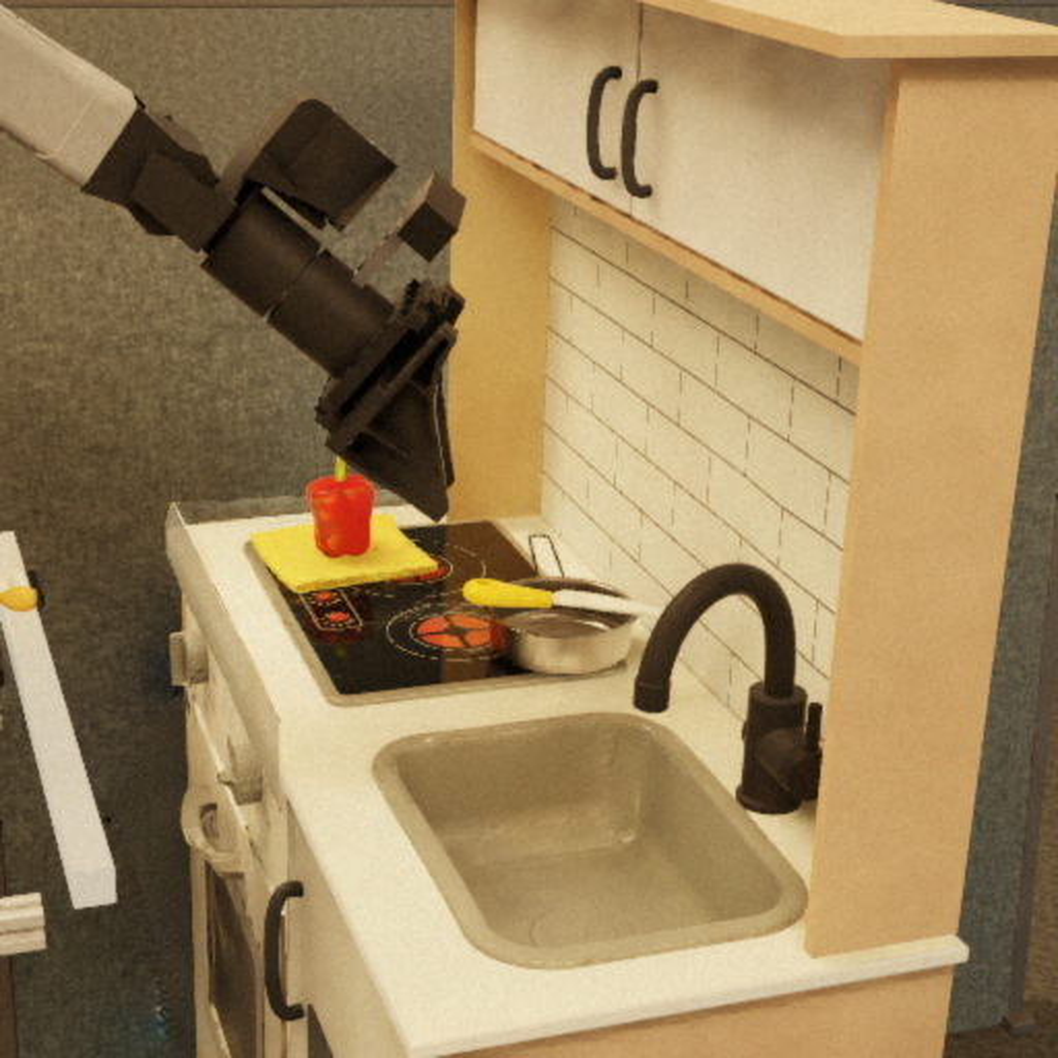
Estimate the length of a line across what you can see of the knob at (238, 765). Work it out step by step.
Real size ≈ 3.8 cm
Edge pixels: (238, 743), (238, 805)
Apparent size = 805 - 743 = 62 px
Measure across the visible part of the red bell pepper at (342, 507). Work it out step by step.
Real size ≈ 4.4 cm
Edge pixels: (309, 507), (374, 507)
Apparent size = 374 - 309 = 65 px
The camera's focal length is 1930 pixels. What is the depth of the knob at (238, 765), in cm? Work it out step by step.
Depth = focal length * real size / apparent size = 1930 * 3.8 / 62 = 118.3 cm
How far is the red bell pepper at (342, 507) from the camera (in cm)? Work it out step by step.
Depth = focal length * real size / apparent size = 1930 * 4.4 / 65 = 130.6 cm
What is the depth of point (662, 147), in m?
1.041
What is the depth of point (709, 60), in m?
0.975
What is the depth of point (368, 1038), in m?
0.964
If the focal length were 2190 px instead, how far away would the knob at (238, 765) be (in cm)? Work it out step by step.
Depth = focal length * real size / apparent size = 2190 * 3.8 / 62 = 134.2 cm
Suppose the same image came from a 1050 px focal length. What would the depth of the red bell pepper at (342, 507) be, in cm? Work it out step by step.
Depth = focal length * real size / apparent size = 1050 * 4.4 / 65 = 71.1 cm
